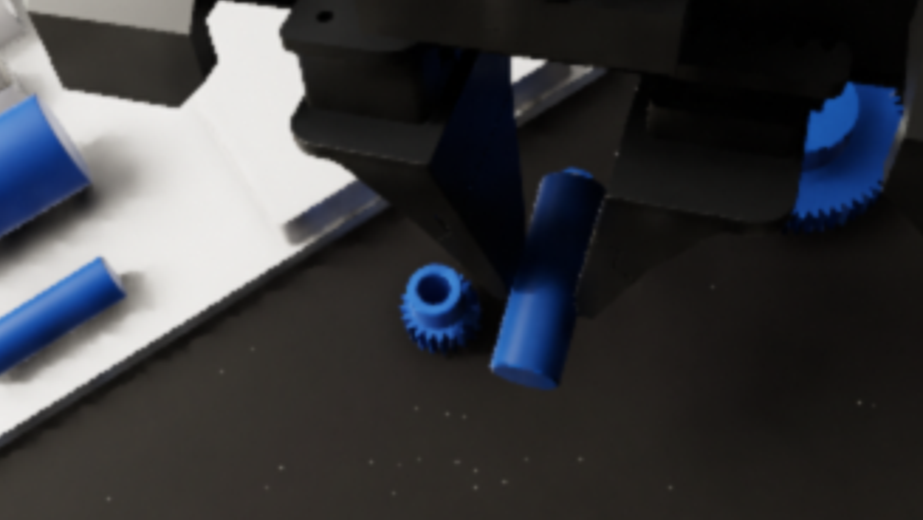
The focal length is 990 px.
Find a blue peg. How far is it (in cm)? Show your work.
Location: (540, 337)
Opposite edges: (523, 384), (576, 172)
Size in pixels = √((576 − 523)² + (384 − 172)²) = 219 px
Real size ≈ 5.1 cm
Distance = focal length × real size / size in pixels = 990 × 5.1 / 219 = 23.1 cm
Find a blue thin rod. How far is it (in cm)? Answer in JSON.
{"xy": [63, 317], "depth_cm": 29.6}
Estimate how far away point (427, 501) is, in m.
0.268
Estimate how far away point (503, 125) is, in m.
0.207
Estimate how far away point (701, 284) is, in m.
0.280
